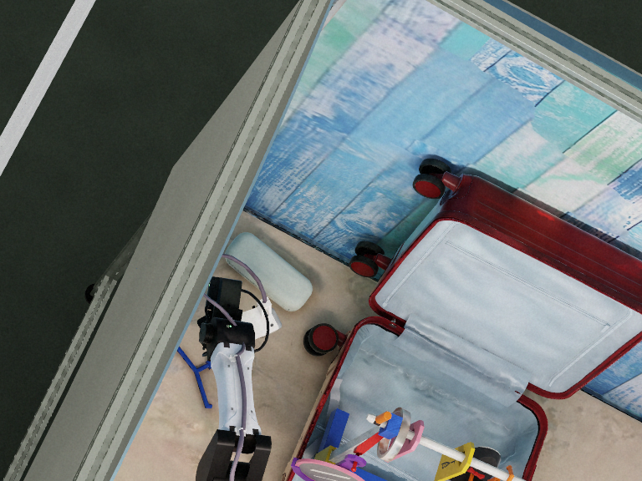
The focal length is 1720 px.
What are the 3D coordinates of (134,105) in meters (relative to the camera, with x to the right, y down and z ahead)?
(-0.449, -0.324, 4.122)

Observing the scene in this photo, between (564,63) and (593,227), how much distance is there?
1.710 ft

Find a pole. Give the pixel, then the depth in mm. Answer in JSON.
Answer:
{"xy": [393, 427], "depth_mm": 2831}

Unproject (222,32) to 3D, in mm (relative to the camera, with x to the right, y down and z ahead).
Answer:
(-244, -517, 4274)

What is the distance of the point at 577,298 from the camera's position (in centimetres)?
296.5

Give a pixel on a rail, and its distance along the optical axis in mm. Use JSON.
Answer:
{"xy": [452, 454], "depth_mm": 2866}

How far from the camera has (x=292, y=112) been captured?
9.720ft

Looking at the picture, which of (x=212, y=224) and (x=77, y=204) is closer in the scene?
(x=212, y=224)

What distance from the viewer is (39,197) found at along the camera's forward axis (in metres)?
3.960

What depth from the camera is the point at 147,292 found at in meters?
2.761

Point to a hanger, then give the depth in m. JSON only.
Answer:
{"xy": [182, 353], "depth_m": 3.132}

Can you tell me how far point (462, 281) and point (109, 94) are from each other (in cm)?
136.6

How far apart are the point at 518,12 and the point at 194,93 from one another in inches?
70.36

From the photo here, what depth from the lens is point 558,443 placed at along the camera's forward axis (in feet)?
11.023

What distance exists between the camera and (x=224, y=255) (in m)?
2.943

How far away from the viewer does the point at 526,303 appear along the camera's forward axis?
3040mm

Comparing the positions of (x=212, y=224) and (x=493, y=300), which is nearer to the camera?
(x=212, y=224)

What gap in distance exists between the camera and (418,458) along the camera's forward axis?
3.231m

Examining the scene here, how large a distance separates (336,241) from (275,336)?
8.98 inches

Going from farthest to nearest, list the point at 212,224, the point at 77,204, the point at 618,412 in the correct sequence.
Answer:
the point at 77,204 > the point at 618,412 > the point at 212,224
